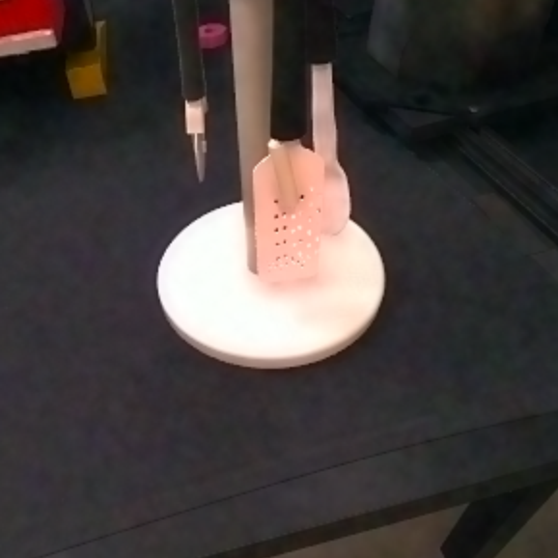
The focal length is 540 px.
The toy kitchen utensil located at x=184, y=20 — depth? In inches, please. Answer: 8.9
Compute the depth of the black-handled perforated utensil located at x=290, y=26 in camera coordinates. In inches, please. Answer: 7.6
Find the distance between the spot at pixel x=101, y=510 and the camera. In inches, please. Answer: 9.4
